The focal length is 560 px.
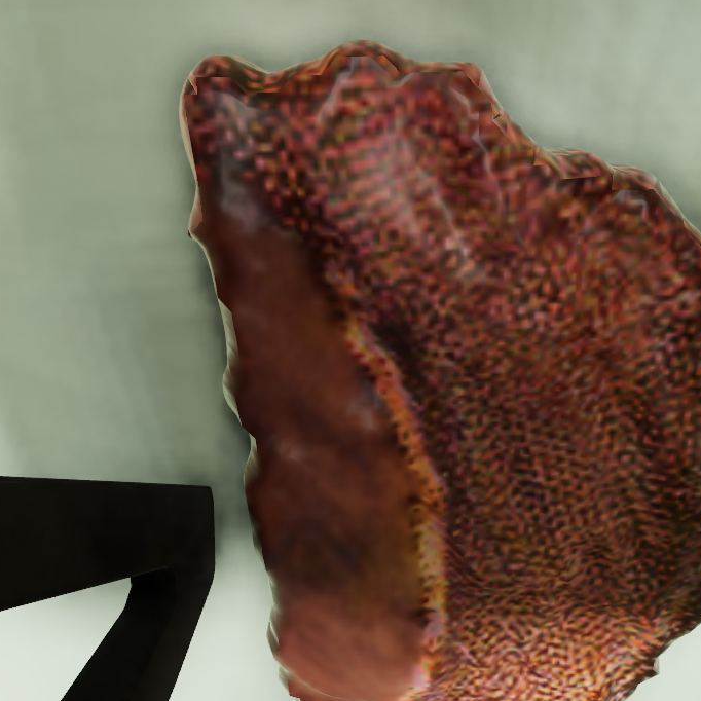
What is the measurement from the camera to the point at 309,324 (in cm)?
6.2

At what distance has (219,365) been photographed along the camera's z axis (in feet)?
0.254

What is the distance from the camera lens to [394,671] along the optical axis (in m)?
0.086

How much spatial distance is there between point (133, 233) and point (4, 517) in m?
0.035

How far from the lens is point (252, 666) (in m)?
0.107

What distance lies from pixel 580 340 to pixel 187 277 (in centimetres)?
4.8

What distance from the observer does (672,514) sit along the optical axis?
0.231 ft

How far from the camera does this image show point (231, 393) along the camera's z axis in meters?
0.066

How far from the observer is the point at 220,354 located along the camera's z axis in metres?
0.077

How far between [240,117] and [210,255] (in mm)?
14

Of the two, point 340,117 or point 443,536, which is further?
point 443,536

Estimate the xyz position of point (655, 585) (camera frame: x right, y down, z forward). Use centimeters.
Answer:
(4.3, 3.3, 7.7)

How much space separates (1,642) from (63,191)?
82mm

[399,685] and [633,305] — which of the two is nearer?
[633,305]

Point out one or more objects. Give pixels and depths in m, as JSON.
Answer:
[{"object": "brown meat slice", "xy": [449, 476], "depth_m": 0.070}]

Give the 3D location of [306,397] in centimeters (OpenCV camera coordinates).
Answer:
(-0.5, 0.5, 6.5)

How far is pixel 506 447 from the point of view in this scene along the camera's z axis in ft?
0.225
